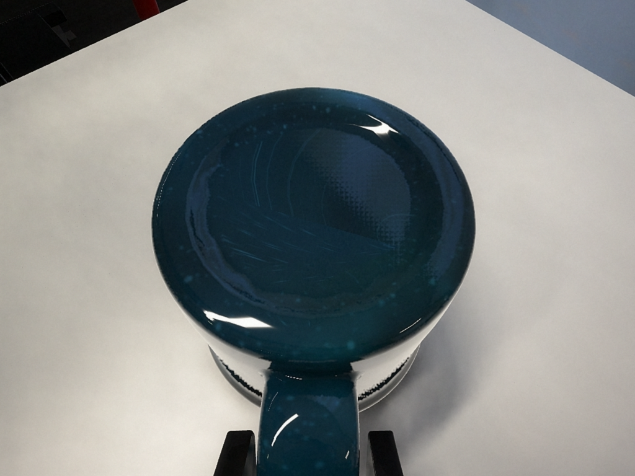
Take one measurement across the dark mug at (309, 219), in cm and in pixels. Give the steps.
True size ≈ 12.4 cm
Endpoints: (251, 97), (391, 390)
Size in pixels = √((391 − 251)² + (390 − 97)²) = 325 px
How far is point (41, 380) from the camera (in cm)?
18.3
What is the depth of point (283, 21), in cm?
30.8
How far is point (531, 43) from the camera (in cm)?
29.7
